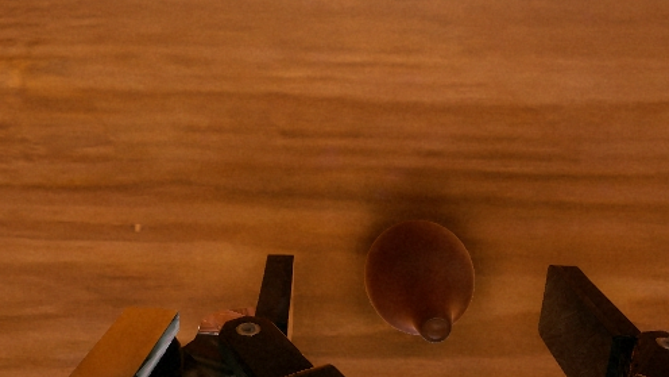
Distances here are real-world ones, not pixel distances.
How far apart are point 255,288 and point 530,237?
0.286 ft

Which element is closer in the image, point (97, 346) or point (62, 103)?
point (97, 346)

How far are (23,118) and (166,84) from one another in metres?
0.04

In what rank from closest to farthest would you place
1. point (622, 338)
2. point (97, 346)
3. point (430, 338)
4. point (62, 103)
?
point (97, 346) < point (622, 338) < point (430, 338) < point (62, 103)

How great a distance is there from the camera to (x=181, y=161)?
0.583 ft

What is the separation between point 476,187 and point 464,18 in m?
0.05

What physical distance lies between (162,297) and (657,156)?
0.515ft

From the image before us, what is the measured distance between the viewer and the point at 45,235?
184 mm

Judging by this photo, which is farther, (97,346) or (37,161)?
(37,161)

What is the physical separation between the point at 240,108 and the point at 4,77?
0.07 metres

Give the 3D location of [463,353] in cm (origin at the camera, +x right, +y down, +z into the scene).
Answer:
(4.2, 5.4, 19.6)

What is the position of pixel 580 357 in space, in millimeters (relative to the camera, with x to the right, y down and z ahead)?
(57, 39, 140)

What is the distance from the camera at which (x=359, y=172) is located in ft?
0.59

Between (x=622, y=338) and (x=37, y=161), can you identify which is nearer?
(x=622, y=338)

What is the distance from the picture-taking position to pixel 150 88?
0.563 ft

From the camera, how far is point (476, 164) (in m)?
0.18

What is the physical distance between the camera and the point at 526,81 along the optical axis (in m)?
0.17

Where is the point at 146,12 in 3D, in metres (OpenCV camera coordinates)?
(-0.052, -0.048, 0.166)

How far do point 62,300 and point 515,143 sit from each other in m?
0.15

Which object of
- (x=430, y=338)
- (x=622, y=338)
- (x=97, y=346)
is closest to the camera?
(x=97, y=346)

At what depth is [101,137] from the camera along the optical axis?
0.17 meters

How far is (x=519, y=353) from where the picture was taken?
0.20m

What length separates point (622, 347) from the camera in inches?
4.96
